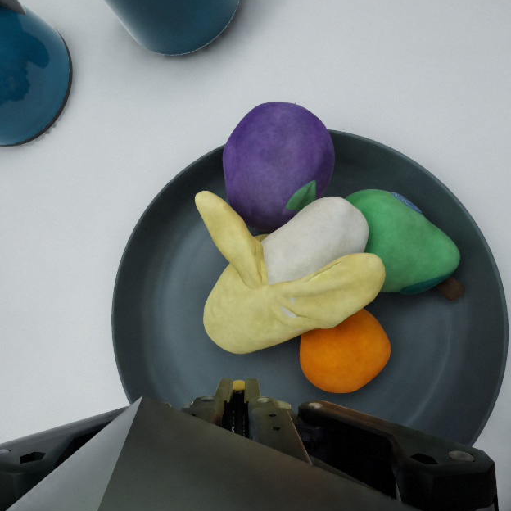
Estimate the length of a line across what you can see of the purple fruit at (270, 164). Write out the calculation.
Actual size ≈ 6.8 cm
Edges: (227, 196), (324, 125)
Size in pixels = √((324 - 227)² + (196 - 125)²) = 120 px
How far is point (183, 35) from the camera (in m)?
0.260
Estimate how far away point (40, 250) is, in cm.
29.6
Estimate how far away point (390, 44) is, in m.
0.253
